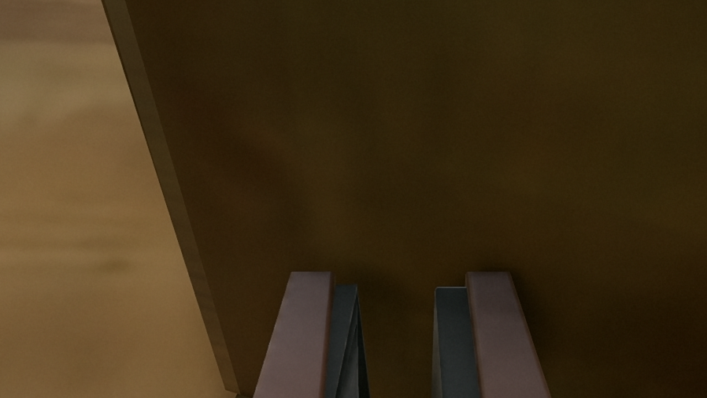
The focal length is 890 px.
Q: State the distance between the gripper fingertips and point column 9, row 241.
A: 12.0 cm.
